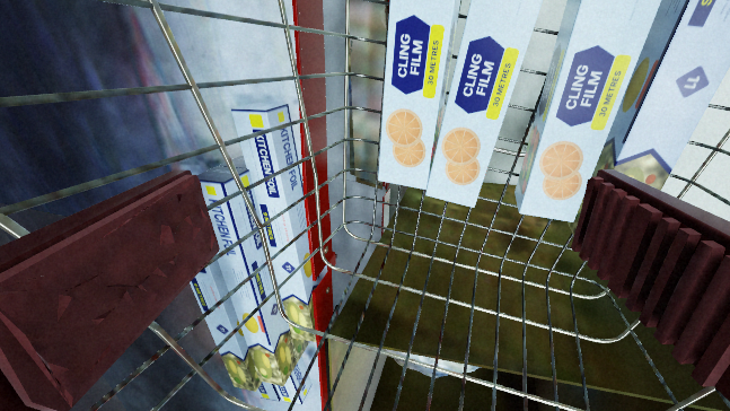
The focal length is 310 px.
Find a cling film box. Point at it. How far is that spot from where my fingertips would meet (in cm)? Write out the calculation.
Where the fingertips would meet: at (398, 212), depth ≈ 7.9 cm
Cling film box: at (425, 63), depth ≈ 21.8 cm
Forward = object depth - fingertip depth = 21.8 - 7.9 = 13.9 cm
Right of the fingertips ≈ 1.5 cm
Down from the fingertips ≈ -10.7 cm
Distance = √(forward² + right² + down²) = √(13.9² + 1.5² + (-10.7)²) = 17.6 cm
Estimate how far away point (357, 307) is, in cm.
36.5
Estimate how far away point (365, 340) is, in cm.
32.5
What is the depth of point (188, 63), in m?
0.324
